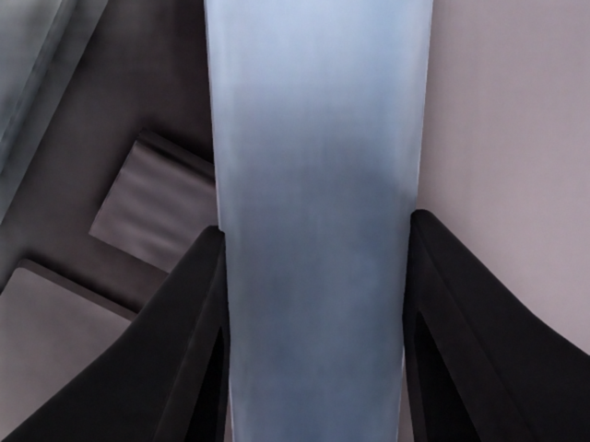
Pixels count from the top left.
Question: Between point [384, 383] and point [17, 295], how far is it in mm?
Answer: 104 millimeters.

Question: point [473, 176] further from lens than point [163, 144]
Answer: No.

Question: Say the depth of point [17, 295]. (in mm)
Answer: 175 millimeters.

